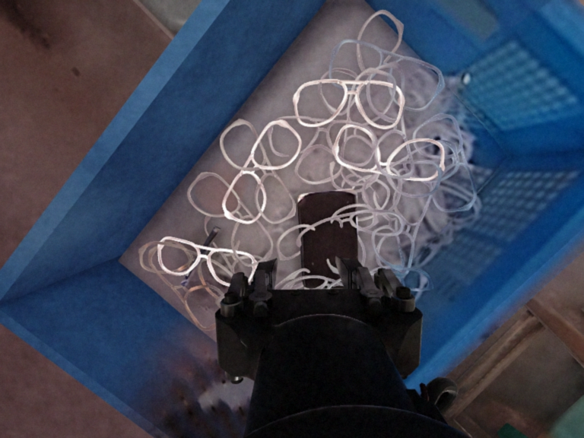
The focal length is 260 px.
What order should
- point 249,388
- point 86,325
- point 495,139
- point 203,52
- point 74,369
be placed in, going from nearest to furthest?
point 203,52
point 74,369
point 86,325
point 495,139
point 249,388

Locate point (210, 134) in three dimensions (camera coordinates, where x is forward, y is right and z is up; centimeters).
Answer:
(39.3, -12.2, 12.6)

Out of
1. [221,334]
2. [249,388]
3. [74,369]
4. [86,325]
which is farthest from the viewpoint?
[249,388]

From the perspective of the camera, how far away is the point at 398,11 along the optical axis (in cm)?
34.9

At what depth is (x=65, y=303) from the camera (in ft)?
1.072

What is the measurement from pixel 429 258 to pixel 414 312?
0.324 m

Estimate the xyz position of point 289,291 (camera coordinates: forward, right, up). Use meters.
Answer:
(0.140, -0.001, -0.039)

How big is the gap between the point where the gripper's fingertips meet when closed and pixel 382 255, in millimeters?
192

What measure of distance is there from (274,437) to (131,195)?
36.0cm

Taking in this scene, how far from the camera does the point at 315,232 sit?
1.136 ft

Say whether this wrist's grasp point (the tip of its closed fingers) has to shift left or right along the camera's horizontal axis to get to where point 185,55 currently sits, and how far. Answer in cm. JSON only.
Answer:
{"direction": "left", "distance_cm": 10.7}

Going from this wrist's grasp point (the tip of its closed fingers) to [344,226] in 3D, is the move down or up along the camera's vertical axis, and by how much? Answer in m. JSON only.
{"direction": "up", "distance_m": 0.027}

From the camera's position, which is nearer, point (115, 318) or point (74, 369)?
point (74, 369)

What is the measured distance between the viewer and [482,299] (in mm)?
284

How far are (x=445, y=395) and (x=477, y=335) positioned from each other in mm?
204

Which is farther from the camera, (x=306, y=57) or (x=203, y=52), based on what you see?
(x=306, y=57)

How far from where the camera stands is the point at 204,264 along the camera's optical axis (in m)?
0.389

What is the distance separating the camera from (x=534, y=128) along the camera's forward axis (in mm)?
342

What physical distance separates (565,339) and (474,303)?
34.4 cm

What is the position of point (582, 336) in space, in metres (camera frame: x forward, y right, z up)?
(0.445, 0.491, -0.199)

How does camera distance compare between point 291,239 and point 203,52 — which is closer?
point 203,52

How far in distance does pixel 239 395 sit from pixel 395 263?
12.33 inches

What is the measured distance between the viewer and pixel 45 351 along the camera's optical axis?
28.0cm

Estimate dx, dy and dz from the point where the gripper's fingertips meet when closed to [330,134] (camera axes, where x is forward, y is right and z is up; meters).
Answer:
(0.115, 0.038, 0.148)

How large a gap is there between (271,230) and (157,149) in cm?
17.0

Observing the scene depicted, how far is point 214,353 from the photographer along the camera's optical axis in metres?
0.438

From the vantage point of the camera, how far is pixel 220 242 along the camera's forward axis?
37.8 cm
